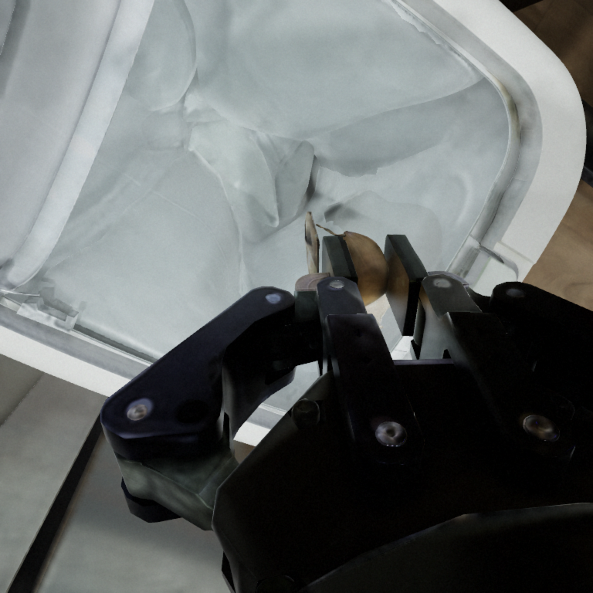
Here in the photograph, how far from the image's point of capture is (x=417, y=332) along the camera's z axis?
0.439 feet

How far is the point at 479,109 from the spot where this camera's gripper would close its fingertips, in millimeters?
218

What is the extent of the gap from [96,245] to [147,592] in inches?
9.19

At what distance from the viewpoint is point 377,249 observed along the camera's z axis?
6.19 inches

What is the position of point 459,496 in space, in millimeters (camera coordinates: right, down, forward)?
(26, 32, 70)

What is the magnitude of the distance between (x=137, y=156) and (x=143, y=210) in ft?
0.47

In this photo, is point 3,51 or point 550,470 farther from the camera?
point 3,51

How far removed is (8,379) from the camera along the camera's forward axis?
1.201 ft

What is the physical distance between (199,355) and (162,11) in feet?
1.07

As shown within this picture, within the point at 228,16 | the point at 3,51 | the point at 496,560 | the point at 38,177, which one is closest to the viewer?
the point at 496,560

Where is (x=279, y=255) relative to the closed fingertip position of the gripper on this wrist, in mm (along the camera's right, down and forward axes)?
(-48, -41, 429)

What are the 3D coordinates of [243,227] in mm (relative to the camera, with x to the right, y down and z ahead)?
(-78, -102, 649)

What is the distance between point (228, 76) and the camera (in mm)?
383

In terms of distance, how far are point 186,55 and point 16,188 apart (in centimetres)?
19.4

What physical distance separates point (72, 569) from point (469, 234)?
12.41 inches

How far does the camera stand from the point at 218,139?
0.56m

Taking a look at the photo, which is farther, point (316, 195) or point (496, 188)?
point (316, 195)

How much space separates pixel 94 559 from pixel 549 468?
0.28 meters

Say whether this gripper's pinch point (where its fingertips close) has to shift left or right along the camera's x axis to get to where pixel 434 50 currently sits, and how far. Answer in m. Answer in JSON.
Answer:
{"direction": "right", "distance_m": 0.056}

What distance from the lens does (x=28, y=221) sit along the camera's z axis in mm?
290

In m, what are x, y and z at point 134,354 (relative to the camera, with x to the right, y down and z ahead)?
(-0.114, 0.040, 0.309)

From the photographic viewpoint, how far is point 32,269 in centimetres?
28.7

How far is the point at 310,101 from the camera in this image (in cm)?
37.0

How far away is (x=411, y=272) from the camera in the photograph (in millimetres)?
138

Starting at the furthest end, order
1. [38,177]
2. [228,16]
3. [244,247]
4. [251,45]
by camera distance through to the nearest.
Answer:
[244,247], [251,45], [228,16], [38,177]

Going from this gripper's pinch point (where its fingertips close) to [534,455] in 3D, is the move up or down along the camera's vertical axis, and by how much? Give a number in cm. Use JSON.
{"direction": "down", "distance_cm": 4.0}

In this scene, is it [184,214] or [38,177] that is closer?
[38,177]
